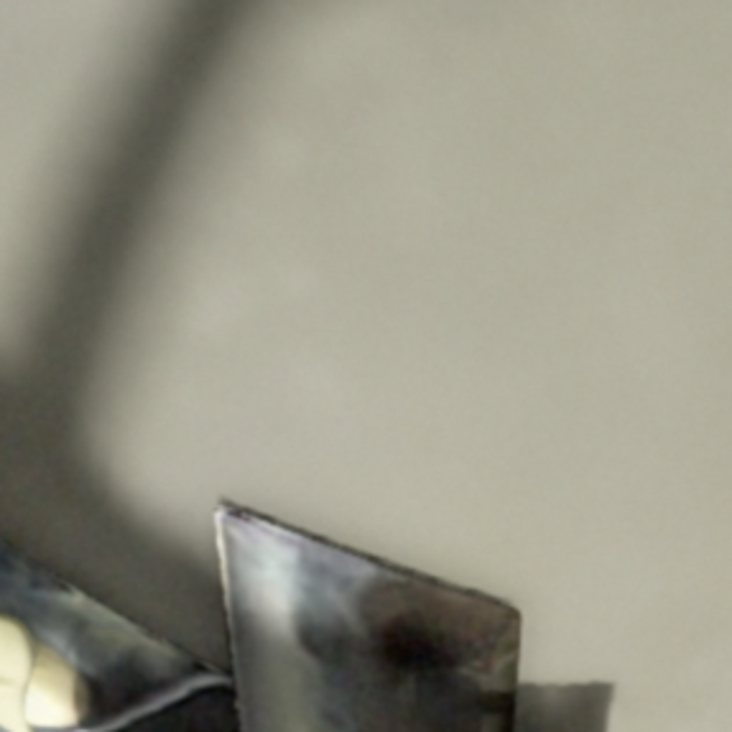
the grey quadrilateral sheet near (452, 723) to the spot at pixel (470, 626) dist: 3 cm
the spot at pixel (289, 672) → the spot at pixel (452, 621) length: 4 cm
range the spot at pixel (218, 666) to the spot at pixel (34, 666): 5 cm
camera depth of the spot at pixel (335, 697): 12 cm
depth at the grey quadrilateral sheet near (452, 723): 12 cm
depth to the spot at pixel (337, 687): 12 cm
